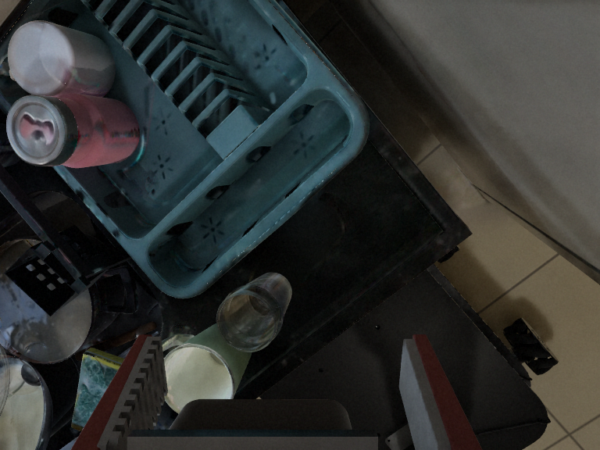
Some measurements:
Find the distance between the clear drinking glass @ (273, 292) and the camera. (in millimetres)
575 millimetres
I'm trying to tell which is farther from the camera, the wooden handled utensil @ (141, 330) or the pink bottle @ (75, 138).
The wooden handled utensil
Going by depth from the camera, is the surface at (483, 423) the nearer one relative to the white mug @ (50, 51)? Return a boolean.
False
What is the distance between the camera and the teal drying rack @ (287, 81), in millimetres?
609 millimetres
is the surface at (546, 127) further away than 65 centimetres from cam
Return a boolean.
False
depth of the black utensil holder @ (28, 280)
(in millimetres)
589 millimetres
